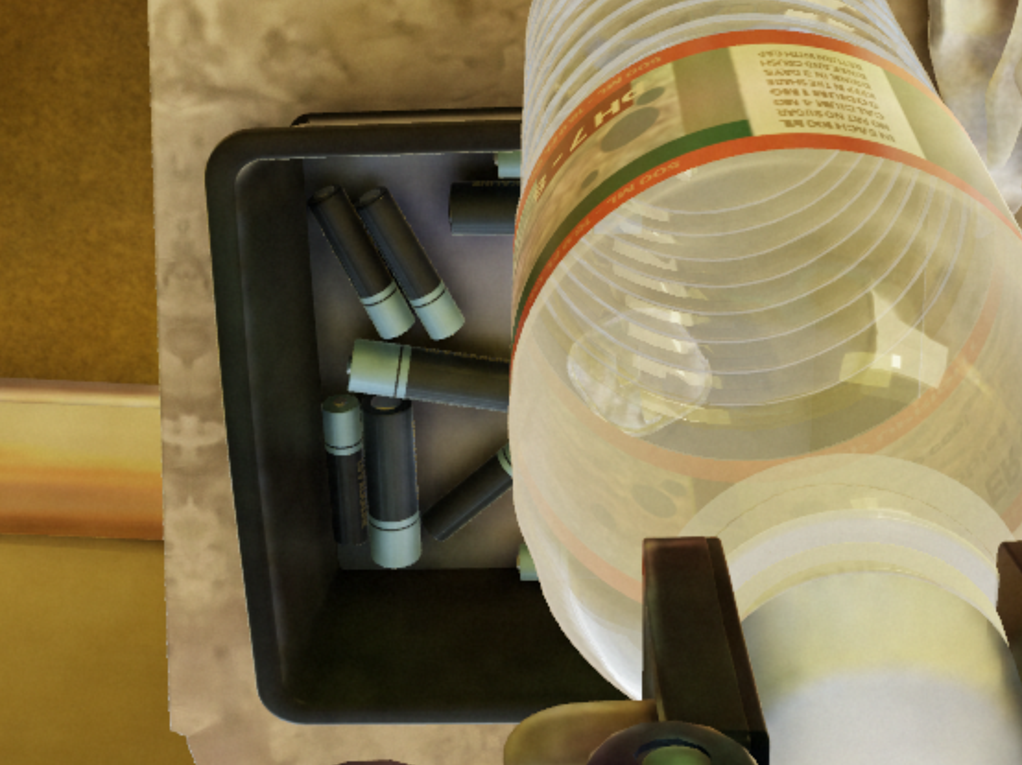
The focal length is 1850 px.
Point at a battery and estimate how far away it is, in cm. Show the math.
Position in the image: (336, 203)
Edge pixels: (321, 188), (400, 333)
Apparent size = √((400 − 321)² + (333 − 188)²) = 165 px
True size ≈ 4.5 cm
Distance = focal length × true size / apparent size = 1850 × 4.5 / 165 = 50.5 cm
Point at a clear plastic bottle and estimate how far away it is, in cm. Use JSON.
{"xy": [692, 48], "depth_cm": 23.2}
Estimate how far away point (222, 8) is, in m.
0.474
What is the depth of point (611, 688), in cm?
49.6
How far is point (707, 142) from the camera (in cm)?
20.4
